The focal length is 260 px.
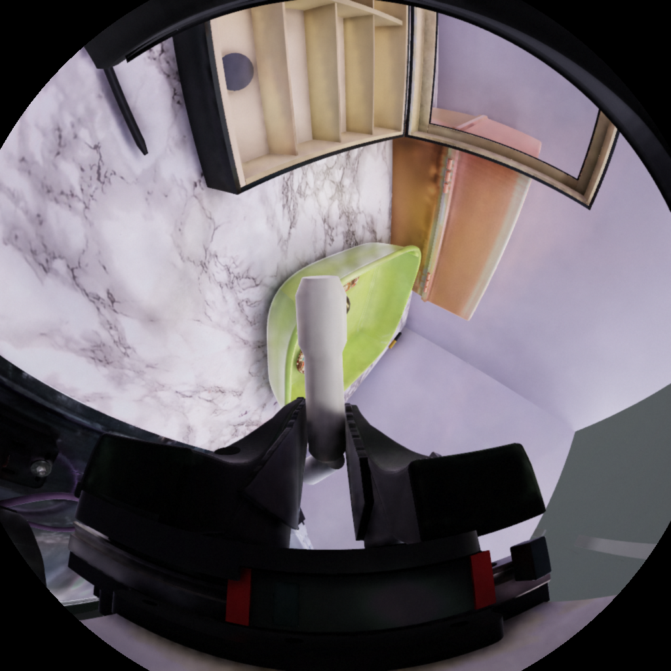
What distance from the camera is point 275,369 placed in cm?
35.0

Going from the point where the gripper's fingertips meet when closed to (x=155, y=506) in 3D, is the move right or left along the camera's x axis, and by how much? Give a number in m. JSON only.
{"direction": "left", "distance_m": 0.019}

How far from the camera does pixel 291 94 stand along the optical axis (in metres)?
0.139

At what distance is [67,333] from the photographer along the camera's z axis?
131mm

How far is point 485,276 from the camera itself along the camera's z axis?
414 mm

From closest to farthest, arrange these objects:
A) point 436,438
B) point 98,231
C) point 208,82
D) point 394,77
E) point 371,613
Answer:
point 371,613 < point 208,82 < point 98,231 < point 394,77 < point 436,438

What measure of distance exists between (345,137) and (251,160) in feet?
0.361

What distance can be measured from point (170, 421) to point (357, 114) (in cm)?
42.9

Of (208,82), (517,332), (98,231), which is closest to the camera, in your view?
(208,82)

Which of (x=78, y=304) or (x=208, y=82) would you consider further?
(x=78, y=304)

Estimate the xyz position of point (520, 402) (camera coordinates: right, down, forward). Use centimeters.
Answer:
(74.2, 26.9, 85.6)

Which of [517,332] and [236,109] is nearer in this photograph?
[236,109]

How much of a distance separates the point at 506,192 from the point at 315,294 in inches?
14.01

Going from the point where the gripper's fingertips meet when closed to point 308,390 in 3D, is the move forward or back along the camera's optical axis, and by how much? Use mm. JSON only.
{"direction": "back", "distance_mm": 30}

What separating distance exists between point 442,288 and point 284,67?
48.2 centimetres

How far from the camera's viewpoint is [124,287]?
6.45 inches

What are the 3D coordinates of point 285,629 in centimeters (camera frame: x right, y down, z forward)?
(-0.5, 3.2, 1.5)

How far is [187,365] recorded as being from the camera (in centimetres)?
26.4

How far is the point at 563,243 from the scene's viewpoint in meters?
0.401

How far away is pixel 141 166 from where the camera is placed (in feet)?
0.408

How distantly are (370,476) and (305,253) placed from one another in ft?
1.015

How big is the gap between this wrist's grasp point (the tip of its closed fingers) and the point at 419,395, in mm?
881

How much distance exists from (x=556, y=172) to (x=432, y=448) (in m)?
0.877

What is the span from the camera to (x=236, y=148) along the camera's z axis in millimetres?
136

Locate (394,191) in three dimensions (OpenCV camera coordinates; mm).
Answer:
(105, -255, 411)

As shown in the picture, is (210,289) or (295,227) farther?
(295,227)

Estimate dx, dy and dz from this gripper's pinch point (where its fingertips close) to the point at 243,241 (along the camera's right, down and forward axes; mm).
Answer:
(-88, -129, 106)
